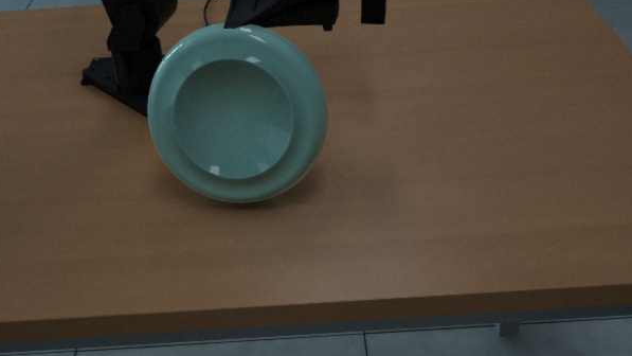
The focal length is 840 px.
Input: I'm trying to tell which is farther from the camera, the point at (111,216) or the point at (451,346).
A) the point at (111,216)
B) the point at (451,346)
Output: B
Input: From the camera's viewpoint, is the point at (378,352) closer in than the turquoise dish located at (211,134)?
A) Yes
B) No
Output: B
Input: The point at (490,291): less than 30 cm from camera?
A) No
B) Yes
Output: A
